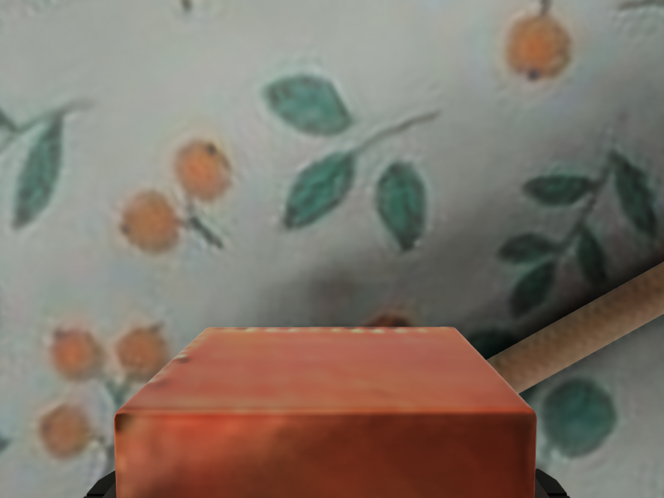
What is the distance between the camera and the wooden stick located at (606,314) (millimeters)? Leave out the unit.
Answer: 202
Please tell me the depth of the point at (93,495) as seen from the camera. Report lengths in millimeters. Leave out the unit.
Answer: 112
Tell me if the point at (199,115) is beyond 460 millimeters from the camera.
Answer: No
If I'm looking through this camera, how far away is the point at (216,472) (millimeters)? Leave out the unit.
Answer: 94
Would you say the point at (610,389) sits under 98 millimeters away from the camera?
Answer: No
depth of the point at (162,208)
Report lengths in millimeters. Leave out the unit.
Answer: 216
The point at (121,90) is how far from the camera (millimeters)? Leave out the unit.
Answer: 214
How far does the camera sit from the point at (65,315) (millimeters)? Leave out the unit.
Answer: 220
